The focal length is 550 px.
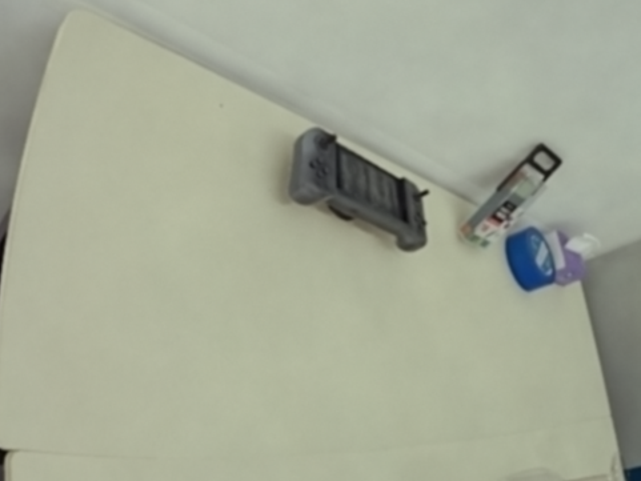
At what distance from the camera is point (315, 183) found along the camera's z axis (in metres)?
0.562

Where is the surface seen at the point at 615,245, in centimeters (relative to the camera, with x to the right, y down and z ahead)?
(72.2, 1.9, 122.9)

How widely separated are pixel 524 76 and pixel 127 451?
0.598 m

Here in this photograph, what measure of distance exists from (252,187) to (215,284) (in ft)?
0.413

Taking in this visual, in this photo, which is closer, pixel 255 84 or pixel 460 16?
pixel 460 16

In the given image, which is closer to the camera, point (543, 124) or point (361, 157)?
point (361, 157)

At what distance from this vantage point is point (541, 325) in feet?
3.221

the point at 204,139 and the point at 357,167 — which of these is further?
the point at 357,167

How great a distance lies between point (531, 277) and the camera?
944 mm

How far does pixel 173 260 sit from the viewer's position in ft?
1.587

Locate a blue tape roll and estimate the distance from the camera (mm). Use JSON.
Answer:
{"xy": [527, 267], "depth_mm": 939}

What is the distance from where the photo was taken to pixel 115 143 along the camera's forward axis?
1.565 ft

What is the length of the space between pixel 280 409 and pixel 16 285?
26.1cm

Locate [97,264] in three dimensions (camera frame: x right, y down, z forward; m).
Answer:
(-0.182, 0.021, 0.429)

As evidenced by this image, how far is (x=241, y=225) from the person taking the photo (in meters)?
0.555

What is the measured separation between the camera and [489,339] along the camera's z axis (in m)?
0.824

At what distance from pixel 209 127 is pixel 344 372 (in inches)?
11.60

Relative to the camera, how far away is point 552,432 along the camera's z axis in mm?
868

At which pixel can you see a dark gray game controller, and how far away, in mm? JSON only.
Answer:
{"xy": [389, 200], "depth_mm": 659}

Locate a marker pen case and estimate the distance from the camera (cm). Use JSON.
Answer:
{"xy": [527, 187], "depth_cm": 80.4}
